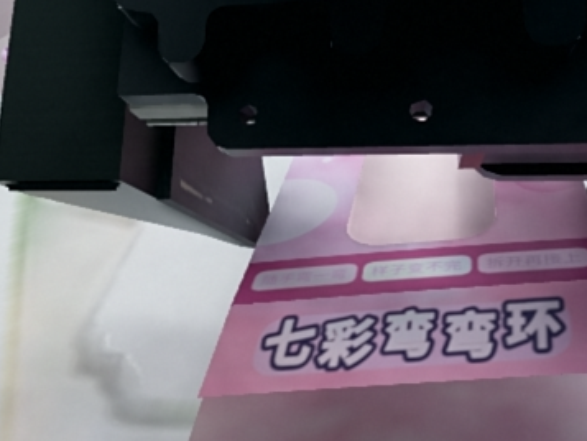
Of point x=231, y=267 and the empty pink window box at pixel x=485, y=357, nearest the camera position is the empty pink window box at pixel x=485, y=357.
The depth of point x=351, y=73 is 0.07 meters.
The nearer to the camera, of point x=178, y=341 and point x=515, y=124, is point x=515, y=124.
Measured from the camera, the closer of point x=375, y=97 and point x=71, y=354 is point x=375, y=97.
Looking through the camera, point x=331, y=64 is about 0.07 meters away.
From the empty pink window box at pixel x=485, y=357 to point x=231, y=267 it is 0.17 meters.
